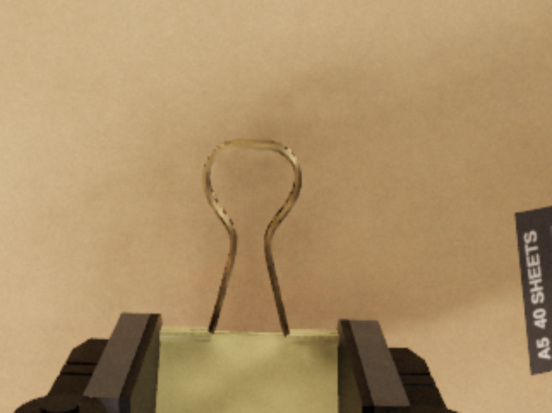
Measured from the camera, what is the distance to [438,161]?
0.592ft

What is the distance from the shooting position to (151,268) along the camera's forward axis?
185 millimetres

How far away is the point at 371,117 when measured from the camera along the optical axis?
178 mm

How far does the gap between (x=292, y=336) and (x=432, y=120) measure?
0.06 meters

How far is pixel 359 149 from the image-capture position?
18.0 cm

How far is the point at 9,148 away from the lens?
17.8 centimetres

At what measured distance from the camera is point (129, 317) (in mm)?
150

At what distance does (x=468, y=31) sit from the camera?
174 millimetres

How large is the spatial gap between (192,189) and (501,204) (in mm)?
63

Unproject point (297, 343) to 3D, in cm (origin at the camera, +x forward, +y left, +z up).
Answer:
(15.4, -0.4, -2.4)

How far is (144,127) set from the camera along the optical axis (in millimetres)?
178

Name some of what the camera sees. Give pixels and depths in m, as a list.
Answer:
- gold binder clip [191,405]: 0.150 m

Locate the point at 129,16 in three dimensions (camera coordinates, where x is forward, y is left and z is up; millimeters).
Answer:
(173, 28, 37)

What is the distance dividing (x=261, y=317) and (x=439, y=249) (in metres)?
0.04

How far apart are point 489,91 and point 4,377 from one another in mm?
118
